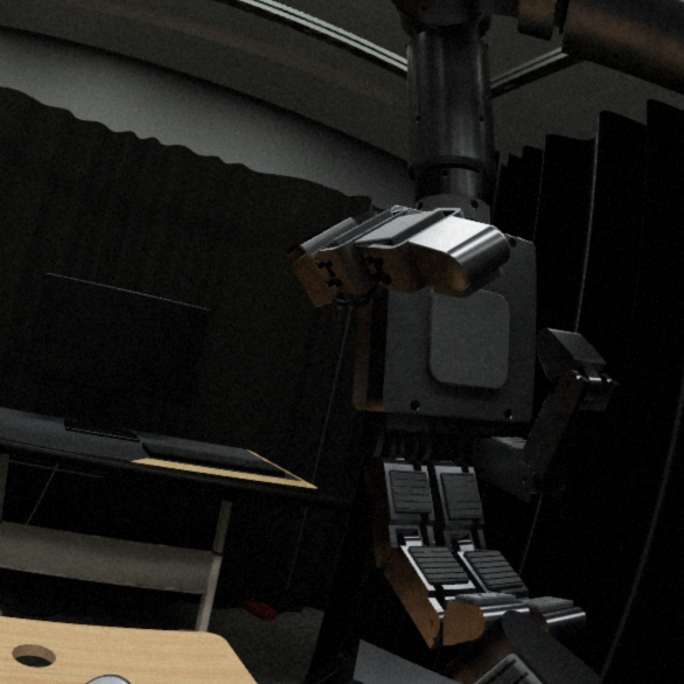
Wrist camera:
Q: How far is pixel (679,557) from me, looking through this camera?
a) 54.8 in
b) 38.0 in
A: b
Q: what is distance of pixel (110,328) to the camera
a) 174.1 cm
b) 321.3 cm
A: a
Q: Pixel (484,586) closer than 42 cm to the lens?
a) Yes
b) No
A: a
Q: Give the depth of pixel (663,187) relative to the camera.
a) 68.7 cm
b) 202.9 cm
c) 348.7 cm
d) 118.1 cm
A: d
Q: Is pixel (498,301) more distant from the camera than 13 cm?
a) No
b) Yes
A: b
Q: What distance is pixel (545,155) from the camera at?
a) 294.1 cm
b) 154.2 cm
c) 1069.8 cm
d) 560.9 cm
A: b
